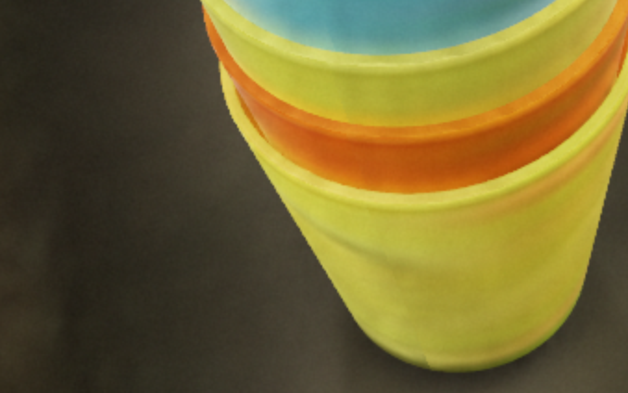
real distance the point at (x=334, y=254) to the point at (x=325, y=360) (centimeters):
5.3
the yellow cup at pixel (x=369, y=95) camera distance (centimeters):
22.1
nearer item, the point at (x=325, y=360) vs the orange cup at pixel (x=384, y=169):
orange cup at pixel (x=384, y=169)
